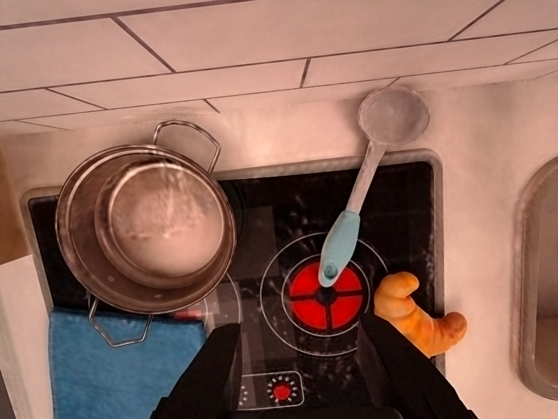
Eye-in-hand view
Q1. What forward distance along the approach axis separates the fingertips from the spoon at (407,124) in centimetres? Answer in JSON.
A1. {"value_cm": 7.1}

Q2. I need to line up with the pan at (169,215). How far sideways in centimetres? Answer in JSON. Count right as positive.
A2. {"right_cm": -8.1}

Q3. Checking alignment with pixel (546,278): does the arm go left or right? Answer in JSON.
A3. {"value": "right"}

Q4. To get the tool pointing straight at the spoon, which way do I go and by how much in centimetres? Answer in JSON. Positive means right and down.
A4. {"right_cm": 7.0, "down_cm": -10.0}

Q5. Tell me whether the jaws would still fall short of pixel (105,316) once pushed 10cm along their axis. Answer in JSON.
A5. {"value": false}

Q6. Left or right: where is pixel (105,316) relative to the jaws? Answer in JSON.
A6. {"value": "left"}

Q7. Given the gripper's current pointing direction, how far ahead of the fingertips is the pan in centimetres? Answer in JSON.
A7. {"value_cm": 6.8}

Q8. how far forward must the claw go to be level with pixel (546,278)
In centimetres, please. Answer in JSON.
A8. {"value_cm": 13.1}

